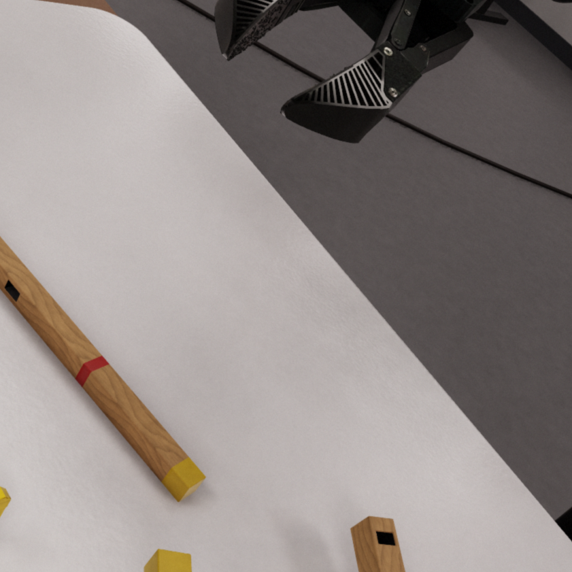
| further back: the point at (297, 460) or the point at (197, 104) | The point at (197, 104). |
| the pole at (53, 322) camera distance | 43.0cm. |
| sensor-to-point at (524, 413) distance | 210.4cm. |
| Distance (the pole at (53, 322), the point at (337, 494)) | 17.8cm. |
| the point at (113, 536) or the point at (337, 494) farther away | The point at (337, 494). |
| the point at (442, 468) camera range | 52.6cm. |
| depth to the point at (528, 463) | 196.6cm. |
